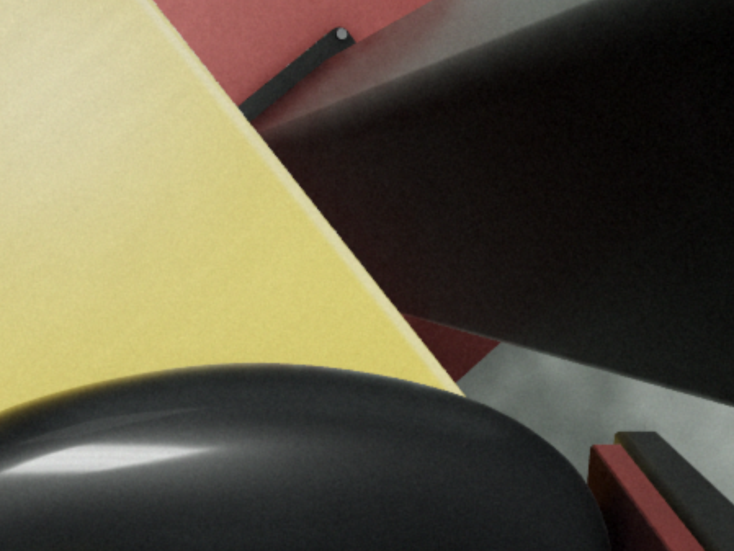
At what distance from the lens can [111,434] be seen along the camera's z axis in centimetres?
8.6

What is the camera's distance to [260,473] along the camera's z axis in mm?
89

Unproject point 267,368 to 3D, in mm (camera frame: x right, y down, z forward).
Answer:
(-9, 9, 94)

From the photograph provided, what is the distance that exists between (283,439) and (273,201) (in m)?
0.097

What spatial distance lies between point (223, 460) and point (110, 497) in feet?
0.034

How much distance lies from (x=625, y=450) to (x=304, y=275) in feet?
0.285

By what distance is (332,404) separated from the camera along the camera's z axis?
0.092 metres

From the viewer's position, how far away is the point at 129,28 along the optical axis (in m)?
0.173

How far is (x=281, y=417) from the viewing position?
9.0cm

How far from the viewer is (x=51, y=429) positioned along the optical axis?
0.085 m

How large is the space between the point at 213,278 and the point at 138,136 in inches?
1.13

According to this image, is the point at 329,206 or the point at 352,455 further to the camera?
the point at 329,206

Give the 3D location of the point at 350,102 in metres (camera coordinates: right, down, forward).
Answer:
(-0.008, -0.083, 0.481)

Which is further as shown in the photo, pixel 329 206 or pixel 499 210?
pixel 329 206

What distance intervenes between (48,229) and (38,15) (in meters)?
0.037

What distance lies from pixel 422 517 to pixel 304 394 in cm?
1.6

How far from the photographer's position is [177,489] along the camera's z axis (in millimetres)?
87

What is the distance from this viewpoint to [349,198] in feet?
1.843

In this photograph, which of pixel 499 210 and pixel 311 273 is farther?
pixel 499 210

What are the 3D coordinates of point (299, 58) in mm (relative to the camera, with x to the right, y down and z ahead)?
(-60, -193, 888)

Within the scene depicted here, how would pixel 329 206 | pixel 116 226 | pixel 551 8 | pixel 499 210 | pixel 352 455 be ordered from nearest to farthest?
pixel 352 455, pixel 116 226, pixel 551 8, pixel 499 210, pixel 329 206

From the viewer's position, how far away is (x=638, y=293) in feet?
1.137

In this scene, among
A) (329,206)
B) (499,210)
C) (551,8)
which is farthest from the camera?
(329,206)
